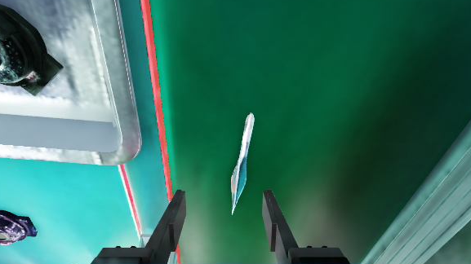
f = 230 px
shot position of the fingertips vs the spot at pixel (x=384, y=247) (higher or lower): higher
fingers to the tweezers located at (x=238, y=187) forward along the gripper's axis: 1.3 inches
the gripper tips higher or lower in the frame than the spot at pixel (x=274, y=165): lower
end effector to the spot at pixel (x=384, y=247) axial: 2.4 inches
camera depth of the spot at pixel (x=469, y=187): 8.3 inches
